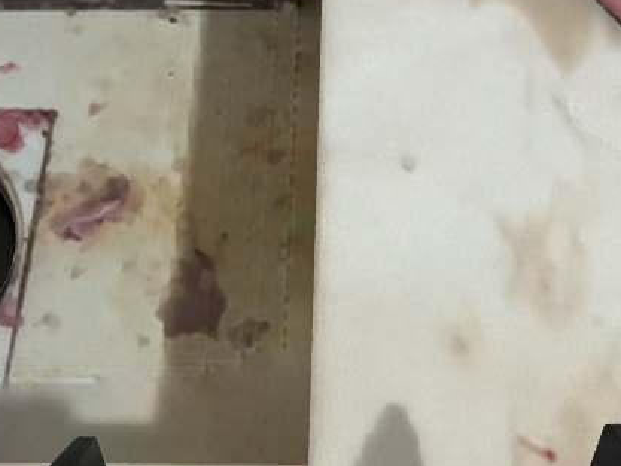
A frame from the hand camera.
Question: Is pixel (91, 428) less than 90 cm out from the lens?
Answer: Yes.

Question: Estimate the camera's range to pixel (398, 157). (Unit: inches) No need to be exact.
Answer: 9 in.

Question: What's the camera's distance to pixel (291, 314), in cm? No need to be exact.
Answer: 52 cm.

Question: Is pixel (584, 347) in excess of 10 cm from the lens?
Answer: Yes.

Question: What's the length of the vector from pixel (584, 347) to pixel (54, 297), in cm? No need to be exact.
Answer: 43 cm.

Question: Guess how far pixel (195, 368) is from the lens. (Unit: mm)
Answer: 505 mm.

